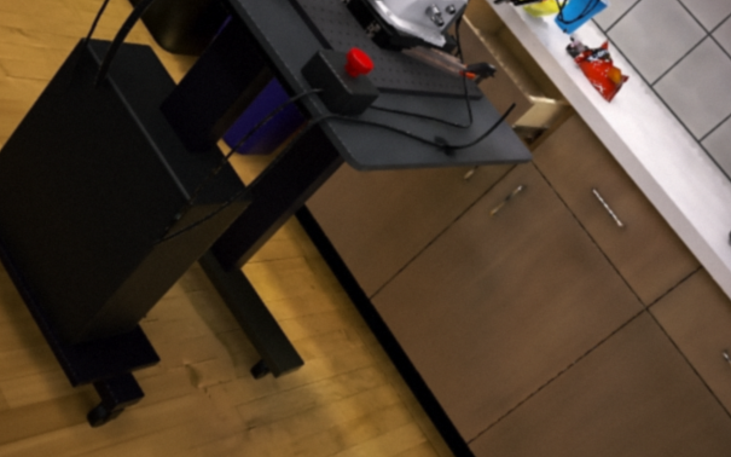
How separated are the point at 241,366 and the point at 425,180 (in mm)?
644

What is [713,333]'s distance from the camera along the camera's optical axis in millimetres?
2045

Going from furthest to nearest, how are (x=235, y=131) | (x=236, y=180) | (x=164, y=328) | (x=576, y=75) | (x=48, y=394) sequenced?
(x=235, y=131) → (x=576, y=75) → (x=164, y=328) → (x=48, y=394) → (x=236, y=180)

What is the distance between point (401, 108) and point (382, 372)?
107.4 cm

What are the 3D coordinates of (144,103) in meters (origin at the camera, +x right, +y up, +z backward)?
(-0.360, 0.204, -1.595)

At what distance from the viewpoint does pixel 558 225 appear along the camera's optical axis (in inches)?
87.29

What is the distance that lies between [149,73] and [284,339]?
732 millimetres

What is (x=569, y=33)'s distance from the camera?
2.42 m

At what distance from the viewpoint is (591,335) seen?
2188mm

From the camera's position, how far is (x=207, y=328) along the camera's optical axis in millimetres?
2158

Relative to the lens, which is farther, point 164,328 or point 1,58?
point 1,58

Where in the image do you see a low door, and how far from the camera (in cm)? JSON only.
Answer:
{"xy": [492, 328], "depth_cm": 232.0}

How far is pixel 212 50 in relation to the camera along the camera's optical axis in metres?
1.55

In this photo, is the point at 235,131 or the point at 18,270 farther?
the point at 235,131

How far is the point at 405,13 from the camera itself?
167.3 centimetres

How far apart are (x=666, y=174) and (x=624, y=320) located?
334 millimetres

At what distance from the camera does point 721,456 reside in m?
2.05

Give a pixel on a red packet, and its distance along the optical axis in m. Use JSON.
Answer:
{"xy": [610, 81], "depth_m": 2.236}

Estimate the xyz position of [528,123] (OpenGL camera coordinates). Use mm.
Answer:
(363, 233, -2189)
